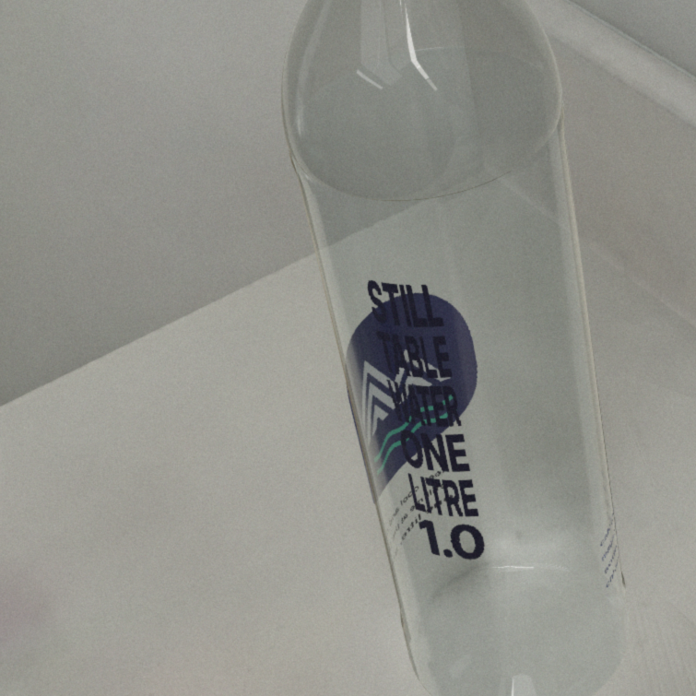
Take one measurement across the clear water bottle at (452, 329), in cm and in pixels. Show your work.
Physical size ≈ 6.9 cm
Opposite edges: (337, 344), (587, 312)
Apparent size = √((587 − 337)² + (344 − 312)²) = 252 px
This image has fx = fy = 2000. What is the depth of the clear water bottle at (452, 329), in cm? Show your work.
Depth = focal length × physical size / apparent size = 2000 × 6.9 / 252 = 54.8 cm
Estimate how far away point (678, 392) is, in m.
0.74
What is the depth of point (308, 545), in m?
0.71
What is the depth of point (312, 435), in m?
0.75
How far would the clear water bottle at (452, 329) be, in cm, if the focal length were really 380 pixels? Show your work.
Depth = focal length × physical size / apparent size = 380 × 6.9 / 252 = 10.4 cm
